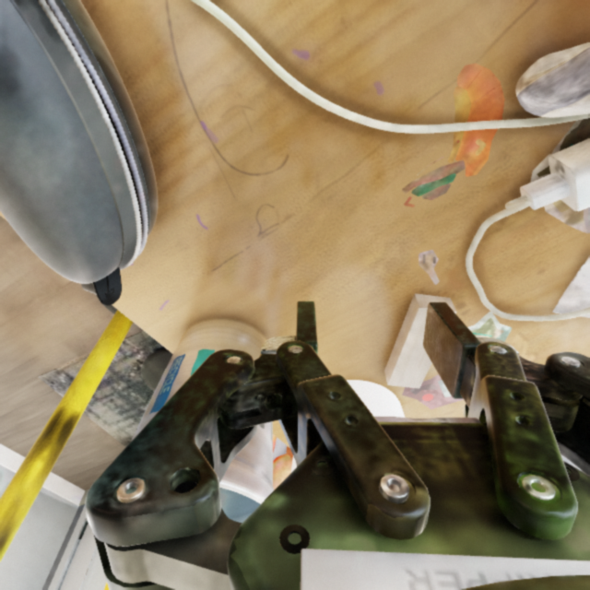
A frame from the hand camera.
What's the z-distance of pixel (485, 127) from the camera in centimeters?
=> 19
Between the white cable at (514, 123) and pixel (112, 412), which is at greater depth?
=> pixel (112, 412)
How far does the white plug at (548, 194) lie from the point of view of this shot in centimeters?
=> 20
